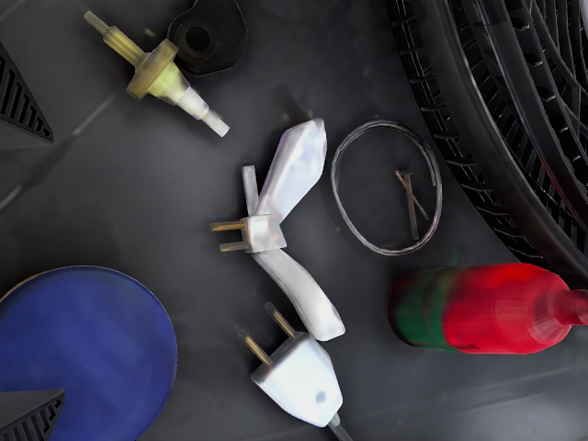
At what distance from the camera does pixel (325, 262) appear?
From where the picture was taken, pixel (325, 262) is about 32 cm away.
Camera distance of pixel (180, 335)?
The distance between the lens and pixel (180, 335) is 28 cm.
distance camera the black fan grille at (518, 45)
Seen from the camera, the black fan grille at (518, 45) lies at a depth of 23 cm.
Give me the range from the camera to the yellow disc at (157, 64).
From where the picture was taken, the yellow disc at (157, 64) is about 26 cm away.
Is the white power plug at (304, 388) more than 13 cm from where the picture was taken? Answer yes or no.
yes
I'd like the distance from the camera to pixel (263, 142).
Pixel (263, 142) appears at a camera distance of 30 cm.
